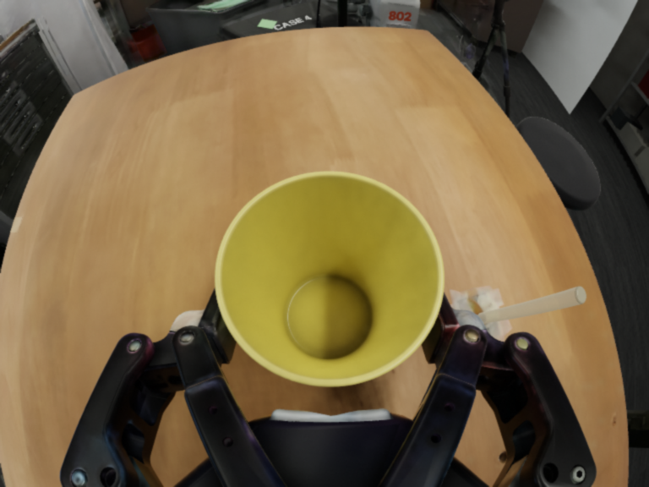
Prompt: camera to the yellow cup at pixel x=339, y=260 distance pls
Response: 0.160 m

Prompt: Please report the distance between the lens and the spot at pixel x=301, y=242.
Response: 0.141 m

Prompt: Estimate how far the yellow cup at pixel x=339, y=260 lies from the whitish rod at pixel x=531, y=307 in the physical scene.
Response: 0.106 m

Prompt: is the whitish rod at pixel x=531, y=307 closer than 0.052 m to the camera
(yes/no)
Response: No

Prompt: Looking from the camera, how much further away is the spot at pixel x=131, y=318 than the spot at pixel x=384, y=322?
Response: 0.027 m

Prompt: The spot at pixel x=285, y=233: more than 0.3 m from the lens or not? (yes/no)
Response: No

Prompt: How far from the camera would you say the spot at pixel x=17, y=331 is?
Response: 0.146 m

